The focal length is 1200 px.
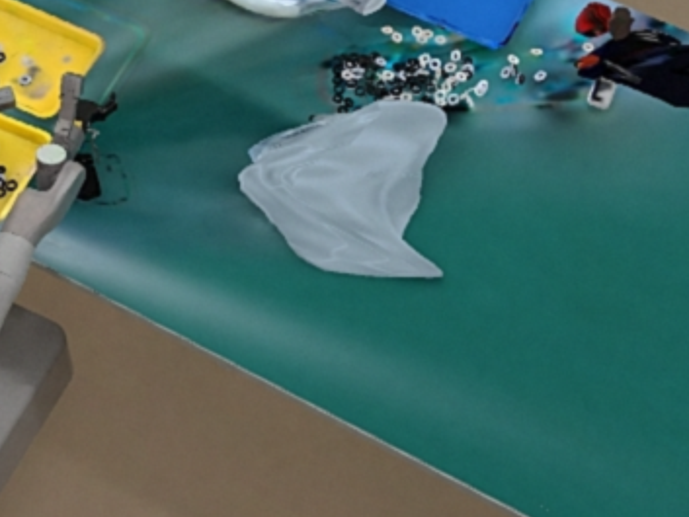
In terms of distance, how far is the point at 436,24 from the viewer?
2866 mm

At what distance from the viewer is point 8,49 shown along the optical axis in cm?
272.6

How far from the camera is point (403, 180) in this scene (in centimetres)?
257.1

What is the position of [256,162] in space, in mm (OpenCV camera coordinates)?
(-185, -202, 2514)

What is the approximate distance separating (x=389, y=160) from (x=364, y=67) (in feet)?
1.118

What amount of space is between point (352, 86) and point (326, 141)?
0.271 m

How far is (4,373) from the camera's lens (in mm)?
2845

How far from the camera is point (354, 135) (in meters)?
2.525

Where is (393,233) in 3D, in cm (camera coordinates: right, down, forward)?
(10.1, -5.3, 251.3)

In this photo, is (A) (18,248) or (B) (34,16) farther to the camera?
(B) (34,16)

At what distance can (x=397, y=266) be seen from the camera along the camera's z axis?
2504mm

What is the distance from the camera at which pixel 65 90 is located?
232.2 centimetres

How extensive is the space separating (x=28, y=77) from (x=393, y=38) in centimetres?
85.1

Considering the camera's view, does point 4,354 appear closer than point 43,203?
No

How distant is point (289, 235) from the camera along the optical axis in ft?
8.242

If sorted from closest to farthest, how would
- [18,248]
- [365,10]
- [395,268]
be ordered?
[18,248] → [395,268] → [365,10]

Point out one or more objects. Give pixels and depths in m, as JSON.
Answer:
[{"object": "yellow tray", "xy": [26, 49], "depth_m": 2.731}, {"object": "blue tray", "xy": [477, 10], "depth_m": 2.904}, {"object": "translucent bag", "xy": [350, 170], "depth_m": 2.507}]

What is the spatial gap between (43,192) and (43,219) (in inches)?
2.23
